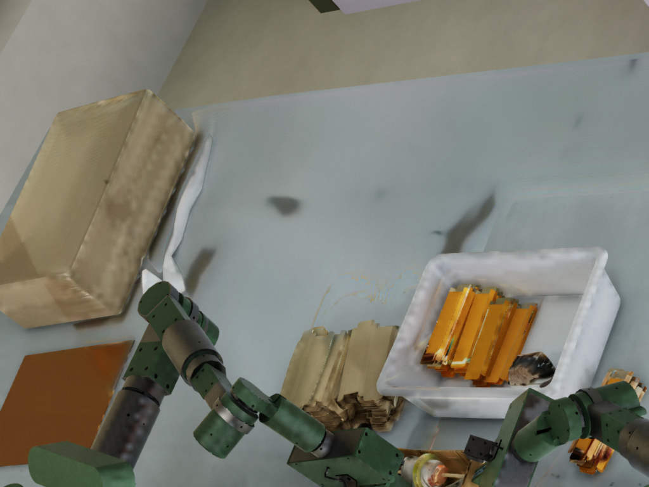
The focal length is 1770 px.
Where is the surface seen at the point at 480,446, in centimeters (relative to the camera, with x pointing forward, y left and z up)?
(222.6, -19.6, -25.5)

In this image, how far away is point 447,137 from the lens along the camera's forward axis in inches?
114.46

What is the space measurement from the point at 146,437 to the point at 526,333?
554 mm

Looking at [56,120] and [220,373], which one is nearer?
[220,373]

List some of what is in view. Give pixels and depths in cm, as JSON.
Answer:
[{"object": "white strip", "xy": [169, 263], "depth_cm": 318.1}, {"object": "flat tan cardboard", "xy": [360, 378], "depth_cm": 254.9}, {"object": "large tan block", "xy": [88, 204], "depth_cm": 320.5}]

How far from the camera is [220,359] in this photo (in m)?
2.385

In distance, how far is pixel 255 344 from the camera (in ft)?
9.506

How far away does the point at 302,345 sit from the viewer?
8.726ft

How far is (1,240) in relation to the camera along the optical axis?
3.332 metres

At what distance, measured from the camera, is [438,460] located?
7.767 ft

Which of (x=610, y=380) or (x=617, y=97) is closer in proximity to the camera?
(x=610, y=380)

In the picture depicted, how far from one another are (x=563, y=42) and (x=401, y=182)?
1.344 meters

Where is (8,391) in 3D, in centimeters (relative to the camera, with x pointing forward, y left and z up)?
(327.9, 58.6, -27.4)

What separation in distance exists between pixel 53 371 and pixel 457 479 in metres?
1.054

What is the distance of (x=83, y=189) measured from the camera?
324.1 centimetres

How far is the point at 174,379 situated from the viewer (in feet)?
8.261

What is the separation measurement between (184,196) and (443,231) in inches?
26.83

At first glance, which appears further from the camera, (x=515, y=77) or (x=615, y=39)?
(x=615, y=39)
